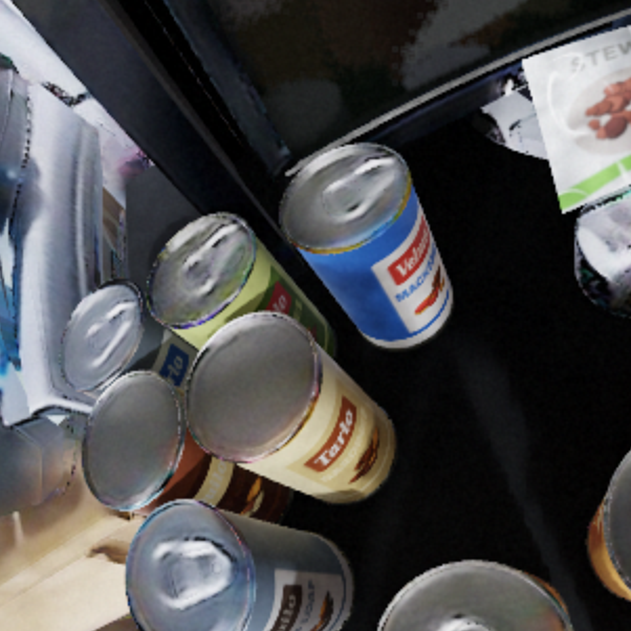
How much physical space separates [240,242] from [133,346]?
6.0 centimetres

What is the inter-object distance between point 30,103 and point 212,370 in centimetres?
30.7

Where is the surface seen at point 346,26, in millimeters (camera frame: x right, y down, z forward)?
(7, -109, 184)

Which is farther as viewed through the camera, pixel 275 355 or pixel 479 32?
pixel 479 32

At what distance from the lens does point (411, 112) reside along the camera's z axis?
0.220m

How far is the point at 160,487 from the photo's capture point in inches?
6.86

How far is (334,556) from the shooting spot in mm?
211

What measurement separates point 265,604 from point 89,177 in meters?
0.336

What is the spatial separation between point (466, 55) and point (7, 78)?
1.090ft

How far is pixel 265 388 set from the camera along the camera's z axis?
6.97 inches

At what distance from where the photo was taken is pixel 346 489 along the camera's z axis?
0.214m

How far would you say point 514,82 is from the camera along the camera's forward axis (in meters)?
0.224

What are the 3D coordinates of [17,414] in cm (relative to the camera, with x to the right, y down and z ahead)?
(-15.3, 4.5, 24.3)

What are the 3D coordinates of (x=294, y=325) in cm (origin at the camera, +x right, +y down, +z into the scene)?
(-0.7, 0.4, 18.4)

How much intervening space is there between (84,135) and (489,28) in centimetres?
32.8

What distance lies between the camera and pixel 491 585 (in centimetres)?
11.9

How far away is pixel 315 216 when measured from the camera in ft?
0.671

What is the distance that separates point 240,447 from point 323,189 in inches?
4.08

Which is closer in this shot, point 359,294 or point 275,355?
point 275,355

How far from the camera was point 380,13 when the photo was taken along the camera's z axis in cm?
18.4
